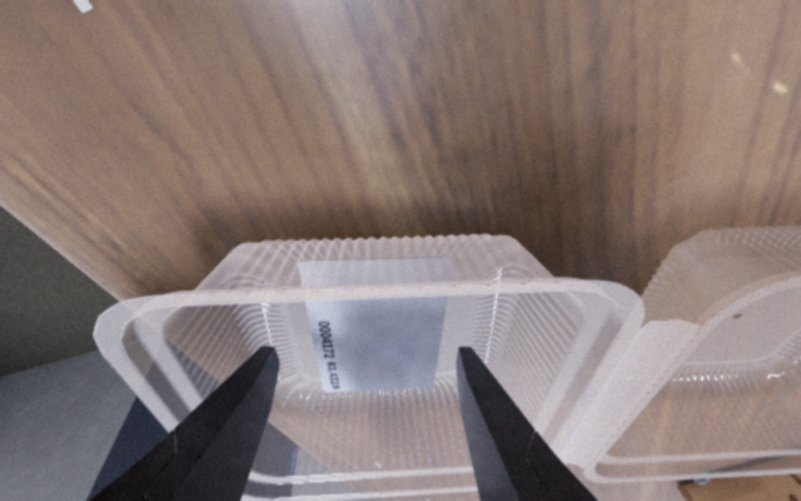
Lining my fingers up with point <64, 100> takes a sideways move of three inches left.
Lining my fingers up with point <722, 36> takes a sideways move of four inches right.
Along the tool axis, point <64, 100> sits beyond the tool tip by one inch.
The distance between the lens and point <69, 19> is three inches.
